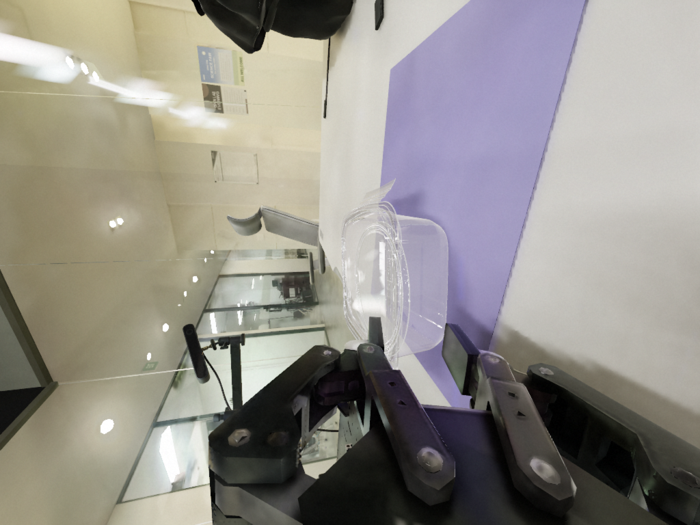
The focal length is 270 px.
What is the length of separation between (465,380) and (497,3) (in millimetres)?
242

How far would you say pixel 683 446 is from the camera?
7.5cm

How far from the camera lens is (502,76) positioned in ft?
0.59

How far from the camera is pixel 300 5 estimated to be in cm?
51.6

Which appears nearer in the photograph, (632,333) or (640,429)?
(640,429)

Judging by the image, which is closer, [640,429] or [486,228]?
[640,429]

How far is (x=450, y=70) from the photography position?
23.3 cm

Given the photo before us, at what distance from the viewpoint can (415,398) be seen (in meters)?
0.08

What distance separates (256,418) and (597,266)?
164 millimetres

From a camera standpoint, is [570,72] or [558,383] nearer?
[558,383]

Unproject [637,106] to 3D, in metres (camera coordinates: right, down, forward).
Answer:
(0.124, -0.067, 0.116)

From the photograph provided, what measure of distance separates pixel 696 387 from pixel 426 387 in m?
0.22

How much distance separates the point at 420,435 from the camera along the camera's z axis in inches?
2.71

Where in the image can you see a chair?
[295, 223]

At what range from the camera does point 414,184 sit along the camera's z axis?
0.30 meters

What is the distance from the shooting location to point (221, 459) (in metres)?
0.07

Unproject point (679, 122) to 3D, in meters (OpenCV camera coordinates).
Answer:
(0.127, -0.054, 0.104)

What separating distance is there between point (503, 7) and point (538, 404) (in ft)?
0.78
